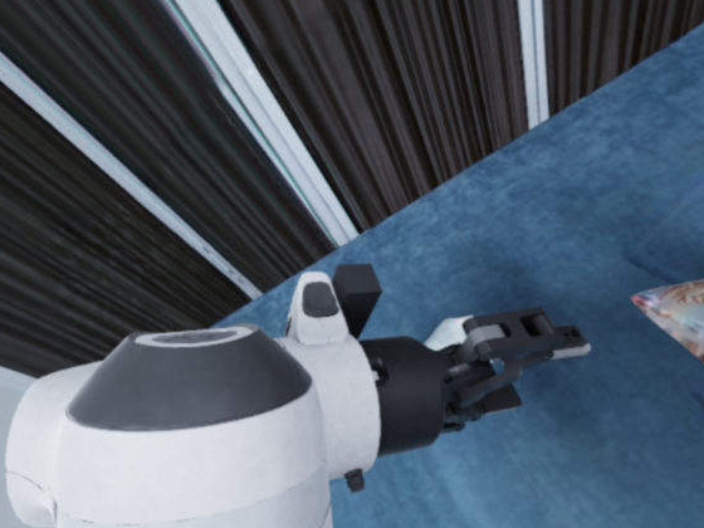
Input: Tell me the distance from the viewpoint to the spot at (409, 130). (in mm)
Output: Roughly 818 mm from the viewpoint.
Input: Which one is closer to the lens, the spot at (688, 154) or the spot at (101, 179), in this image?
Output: The spot at (688, 154) is the nearer one.
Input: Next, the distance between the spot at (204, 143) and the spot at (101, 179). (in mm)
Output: About 349 mm apart.
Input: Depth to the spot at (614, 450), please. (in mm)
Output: Depth: 487 mm.
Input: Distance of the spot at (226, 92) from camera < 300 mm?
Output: no
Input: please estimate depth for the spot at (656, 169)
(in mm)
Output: About 654 mm from the camera.
